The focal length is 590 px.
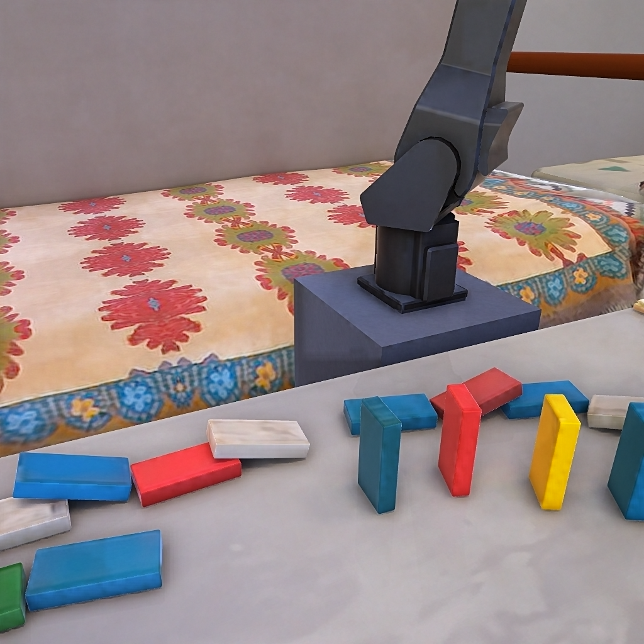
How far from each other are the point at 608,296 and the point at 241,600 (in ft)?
2.23

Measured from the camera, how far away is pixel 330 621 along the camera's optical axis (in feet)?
0.65

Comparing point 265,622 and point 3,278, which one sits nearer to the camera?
point 265,622

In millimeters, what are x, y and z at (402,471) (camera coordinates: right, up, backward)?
(37, -68, -269)

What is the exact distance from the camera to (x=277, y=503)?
0.25 m

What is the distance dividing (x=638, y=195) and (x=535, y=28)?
78.6 centimetres

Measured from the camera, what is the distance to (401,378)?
345mm

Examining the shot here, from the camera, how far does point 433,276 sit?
1.395 ft

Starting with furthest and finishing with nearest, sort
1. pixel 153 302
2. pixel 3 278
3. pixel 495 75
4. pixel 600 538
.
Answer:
pixel 3 278 > pixel 153 302 > pixel 495 75 > pixel 600 538

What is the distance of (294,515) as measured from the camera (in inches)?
9.60

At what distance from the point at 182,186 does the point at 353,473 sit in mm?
925

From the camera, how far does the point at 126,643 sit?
191 mm

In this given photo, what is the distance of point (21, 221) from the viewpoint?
90.3 centimetres

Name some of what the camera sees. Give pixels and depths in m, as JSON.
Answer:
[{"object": "upright yellow block", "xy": [544, 460], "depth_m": 0.246}, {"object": "upright red block", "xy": [466, 415], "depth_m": 0.236}, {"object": "white block", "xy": [288, 439], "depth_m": 0.273}, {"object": "upright blue block", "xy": [379, 490], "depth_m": 0.239}]

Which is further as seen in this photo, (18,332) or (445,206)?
(18,332)

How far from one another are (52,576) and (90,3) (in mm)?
961

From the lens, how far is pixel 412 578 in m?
0.21

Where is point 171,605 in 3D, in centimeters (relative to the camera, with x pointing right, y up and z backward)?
(-5.2, -9.8, -20.4)
